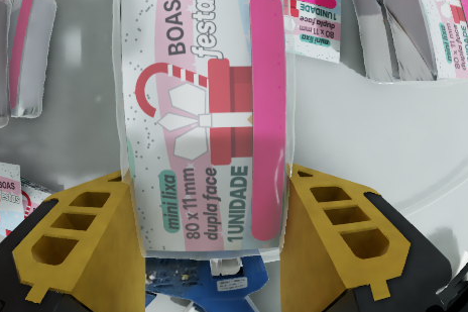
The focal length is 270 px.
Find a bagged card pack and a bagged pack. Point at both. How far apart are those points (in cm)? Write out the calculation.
Bagged card pack: pixel (183, 138), depth ≈ 7.6 cm
Bagged pack: pixel (448, 43), depth ≈ 9.0 cm
Difference across the image ≈ 13.9 cm
Depth difference = 9.0 - 7.6 = 1.4 cm
Total distance = sqrt(difference across the image^2 + depth difference^2) = sqrt(13.9^2 + 1.4^2) = 14.0 cm
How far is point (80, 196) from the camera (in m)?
0.07
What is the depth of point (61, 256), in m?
0.06
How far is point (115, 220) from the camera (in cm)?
6.5
